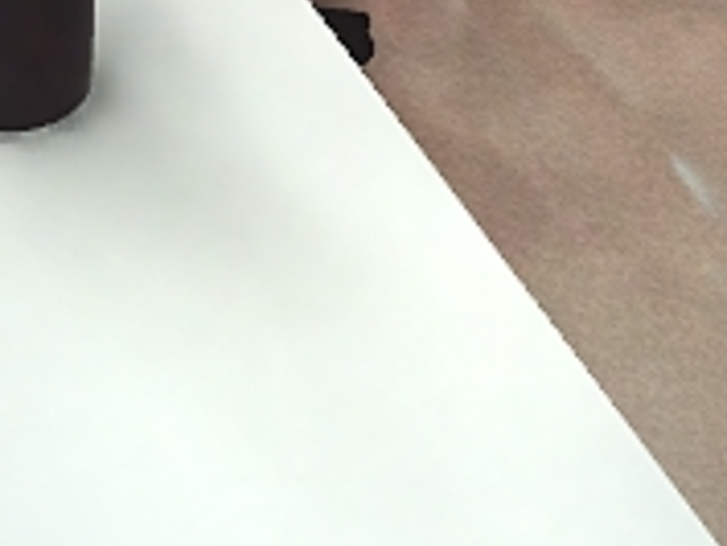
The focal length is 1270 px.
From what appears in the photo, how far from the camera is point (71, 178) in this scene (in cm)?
57.9

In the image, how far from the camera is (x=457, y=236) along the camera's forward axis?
0.62 meters

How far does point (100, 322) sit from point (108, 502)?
87 millimetres

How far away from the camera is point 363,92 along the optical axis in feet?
2.26

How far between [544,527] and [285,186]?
210 millimetres

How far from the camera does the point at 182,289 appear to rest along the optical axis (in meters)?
0.55

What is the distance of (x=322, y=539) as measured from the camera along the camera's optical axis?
18.70 inches

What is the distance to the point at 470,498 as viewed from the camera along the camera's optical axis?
1.664 ft

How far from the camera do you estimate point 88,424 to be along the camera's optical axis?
1.595 feet

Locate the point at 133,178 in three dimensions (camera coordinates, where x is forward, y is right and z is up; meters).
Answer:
(0.590, -0.100, 0.041)

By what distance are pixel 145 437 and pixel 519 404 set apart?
16.2 cm

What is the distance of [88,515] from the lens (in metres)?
0.46

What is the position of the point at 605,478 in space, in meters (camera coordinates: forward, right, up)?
(0.535, 0.104, -0.088)

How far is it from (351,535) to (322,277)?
0.454 feet

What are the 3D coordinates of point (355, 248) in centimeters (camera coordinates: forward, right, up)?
(59.7, -0.3, 1.1)

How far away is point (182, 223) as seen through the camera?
578mm
